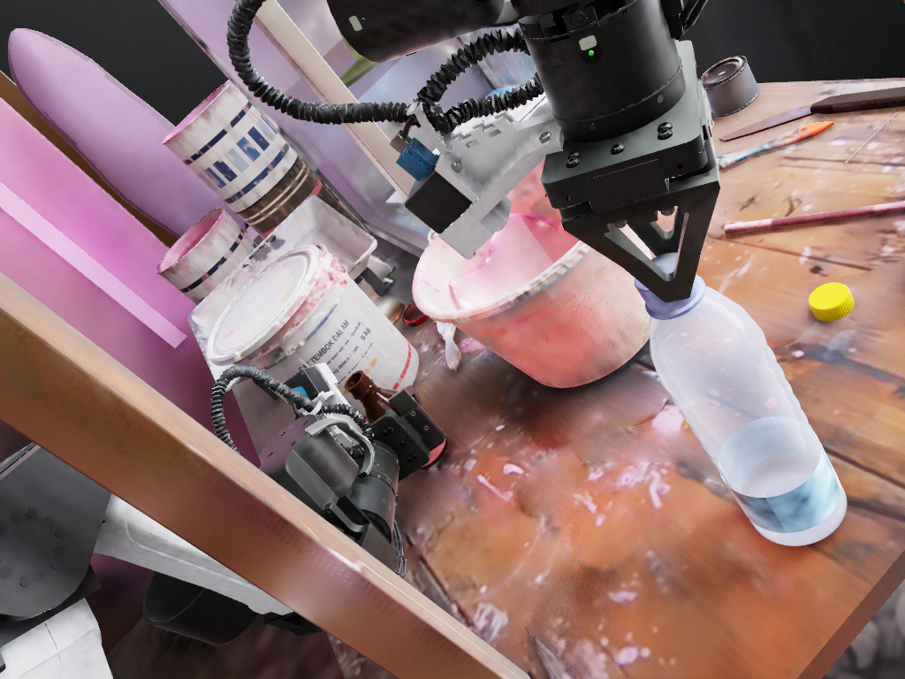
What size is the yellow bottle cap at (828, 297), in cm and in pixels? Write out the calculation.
True size ≈ 3.3 cm
Edge pixels: (822, 284), (839, 319)
Apparent size = √((839 - 822)² + (319 - 284)²) = 39 px
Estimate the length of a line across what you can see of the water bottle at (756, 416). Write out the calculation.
True size ≈ 6.0 cm
Edge pixels: (702, 446), (795, 396)
Apparent size = √((795 - 702)² + (446 - 396)²) = 106 px
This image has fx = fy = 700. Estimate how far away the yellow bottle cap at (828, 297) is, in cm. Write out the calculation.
Depth = focal length × true size / apparent size = 700 × 3.3 / 39 = 59.2 cm
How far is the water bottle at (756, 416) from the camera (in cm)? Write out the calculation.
Depth = focal length × true size / apparent size = 700 × 6.0 / 106 = 39.6 cm
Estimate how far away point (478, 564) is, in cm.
62.0
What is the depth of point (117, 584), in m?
2.312
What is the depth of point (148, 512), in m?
0.318
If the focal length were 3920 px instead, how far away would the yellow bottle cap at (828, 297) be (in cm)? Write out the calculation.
Depth = focal length × true size / apparent size = 3920 × 3.3 / 39 = 331.7 cm
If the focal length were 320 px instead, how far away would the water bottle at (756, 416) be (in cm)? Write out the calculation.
Depth = focal length × true size / apparent size = 320 × 6.0 / 106 = 18.1 cm
